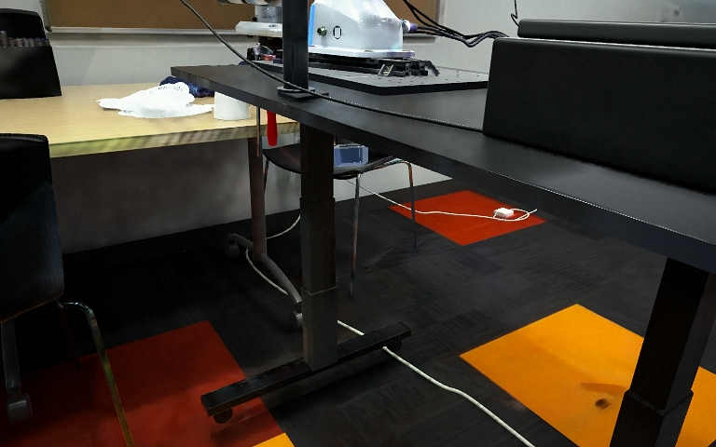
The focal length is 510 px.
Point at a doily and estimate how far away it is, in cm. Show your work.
Location: (148, 101)
Opposite edges: (108, 105), (190, 94)
Size in pixels = √((190 - 108)² + (105 - 94)²) = 83 px
True size ≈ 23.4 cm
Depth = focal length × true size / size in pixels = 510 × 23.4 / 83 = 143.8 cm
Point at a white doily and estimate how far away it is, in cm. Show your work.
Location: (193, 110)
Opposite edges: (122, 115), (211, 107)
Size in pixels = √((211 - 122)² + (115 - 107)²) = 89 px
True size ≈ 23.9 cm
Depth = focal length × true size / size in pixels = 510 × 23.9 / 89 = 137.0 cm
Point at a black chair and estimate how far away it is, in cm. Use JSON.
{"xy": [377, 163], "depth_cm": 195.1}
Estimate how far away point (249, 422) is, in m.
1.34
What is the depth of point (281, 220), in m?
2.51
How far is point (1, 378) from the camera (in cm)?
147.3
